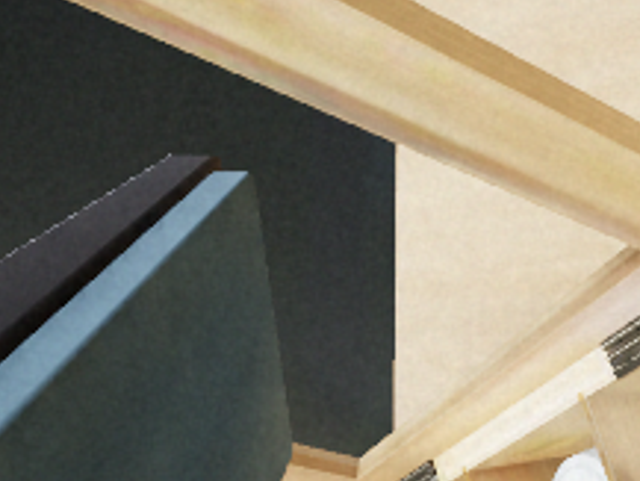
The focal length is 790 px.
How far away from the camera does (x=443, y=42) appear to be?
0.152 meters

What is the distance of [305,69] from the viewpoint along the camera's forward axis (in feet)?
0.519

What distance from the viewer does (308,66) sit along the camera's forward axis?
15.7 cm

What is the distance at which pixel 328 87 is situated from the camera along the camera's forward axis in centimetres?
16.0

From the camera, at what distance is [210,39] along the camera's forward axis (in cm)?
15.7

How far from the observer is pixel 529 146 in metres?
0.164

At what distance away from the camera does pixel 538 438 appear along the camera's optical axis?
257 millimetres

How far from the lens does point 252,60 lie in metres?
0.159

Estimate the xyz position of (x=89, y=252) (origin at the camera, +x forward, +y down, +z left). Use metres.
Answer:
(0.050, 0.001, 0.013)

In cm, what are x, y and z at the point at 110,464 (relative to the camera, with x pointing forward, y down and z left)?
(4.3, 1.2, 1.1)

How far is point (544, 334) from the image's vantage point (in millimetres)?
222
